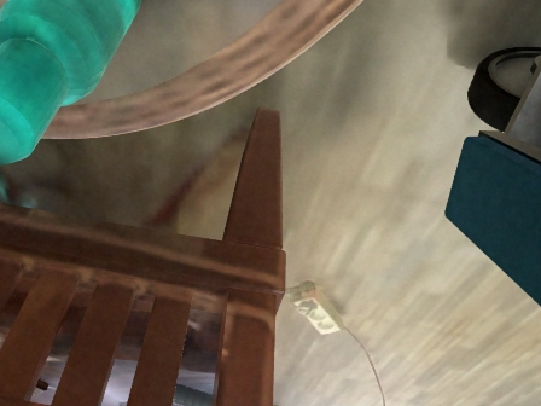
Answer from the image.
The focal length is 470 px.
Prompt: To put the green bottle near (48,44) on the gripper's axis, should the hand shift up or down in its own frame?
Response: up

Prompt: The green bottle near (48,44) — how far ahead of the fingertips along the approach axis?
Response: 10.3 cm

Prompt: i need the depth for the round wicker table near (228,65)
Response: 25.7 cm

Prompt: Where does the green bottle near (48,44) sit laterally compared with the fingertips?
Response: left: 5.8 cm

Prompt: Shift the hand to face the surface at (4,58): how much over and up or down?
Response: left: 6.8 cm; up: 1.0 cm

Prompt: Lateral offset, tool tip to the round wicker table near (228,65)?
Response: right: 1.2 cm

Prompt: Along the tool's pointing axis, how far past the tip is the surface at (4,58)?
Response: 8.6 cm

